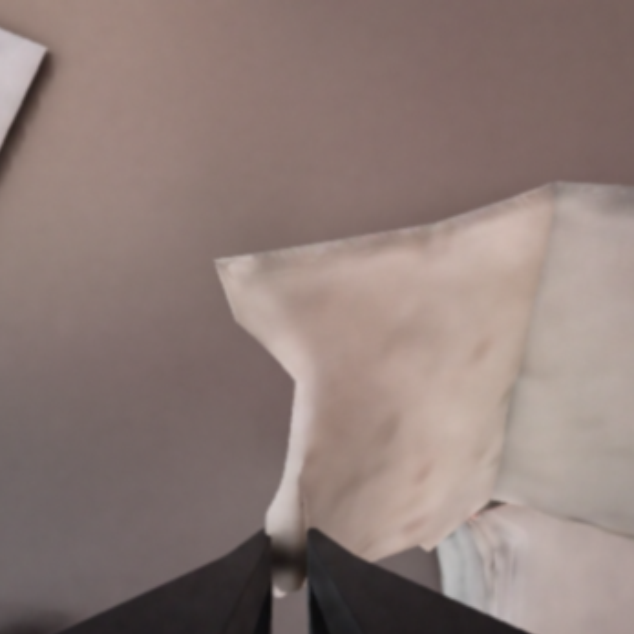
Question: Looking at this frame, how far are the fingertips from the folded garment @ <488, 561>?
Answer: 212mm.

